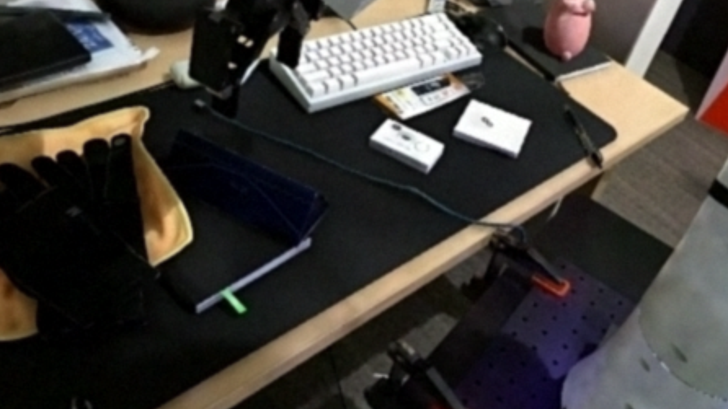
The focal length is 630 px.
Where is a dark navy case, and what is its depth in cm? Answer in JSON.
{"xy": [271, 215], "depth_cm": 66.4}
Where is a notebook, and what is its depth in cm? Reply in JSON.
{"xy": [209, 277], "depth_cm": 62.0}
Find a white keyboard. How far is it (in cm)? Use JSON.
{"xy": [405, 61], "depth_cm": 94.5}
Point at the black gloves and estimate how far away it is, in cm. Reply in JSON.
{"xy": [90, 230], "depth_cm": 60.5}
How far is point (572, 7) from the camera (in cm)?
102.9
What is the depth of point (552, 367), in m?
0.660
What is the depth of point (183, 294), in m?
0.606
